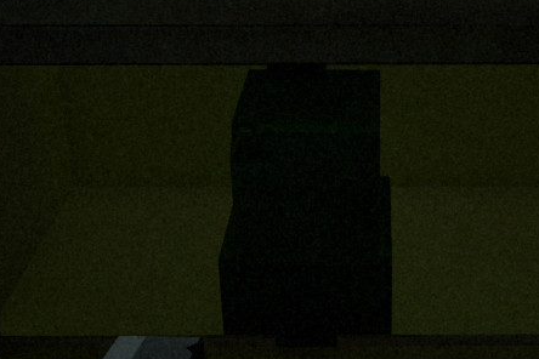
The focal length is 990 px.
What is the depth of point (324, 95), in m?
0.337
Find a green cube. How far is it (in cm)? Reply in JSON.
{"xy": [284, 177], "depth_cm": 31.7}
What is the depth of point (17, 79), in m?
0.417
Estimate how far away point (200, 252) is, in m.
0.439
